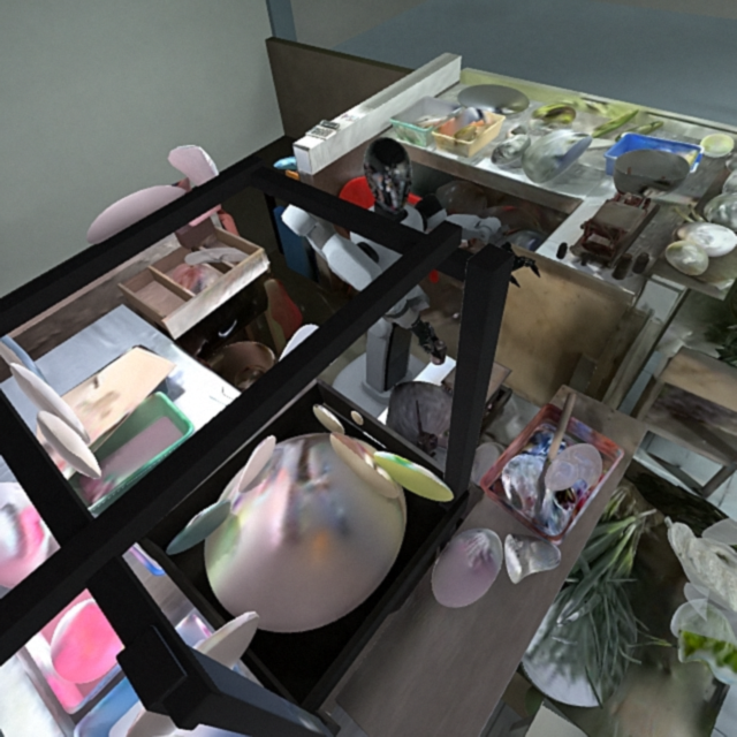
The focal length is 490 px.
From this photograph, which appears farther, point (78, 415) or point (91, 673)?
point (78, 415)

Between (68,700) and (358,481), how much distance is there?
3.108ft

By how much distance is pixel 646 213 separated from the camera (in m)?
2.401

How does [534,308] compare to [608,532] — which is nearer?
[608,532]

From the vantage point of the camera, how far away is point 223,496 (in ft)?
3.906

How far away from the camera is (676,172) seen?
7.440 feet

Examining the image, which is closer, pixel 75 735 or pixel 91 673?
pixel 75 735

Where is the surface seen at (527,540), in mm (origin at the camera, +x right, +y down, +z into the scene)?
(408, 440, 1248)

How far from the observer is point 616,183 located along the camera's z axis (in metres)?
2.259

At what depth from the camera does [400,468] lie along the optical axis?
109.1cm

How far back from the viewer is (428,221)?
190.4 centimetres

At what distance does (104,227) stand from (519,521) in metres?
2.094

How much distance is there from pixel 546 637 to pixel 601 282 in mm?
1417

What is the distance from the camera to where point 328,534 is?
1081mm

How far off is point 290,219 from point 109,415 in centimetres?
97.5

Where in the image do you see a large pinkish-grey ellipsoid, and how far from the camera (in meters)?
(340, 536), 1.080 meters

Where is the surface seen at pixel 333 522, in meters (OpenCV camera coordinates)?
(-0.079, 0.346, 1.099)

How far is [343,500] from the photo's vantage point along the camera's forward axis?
3.722ft
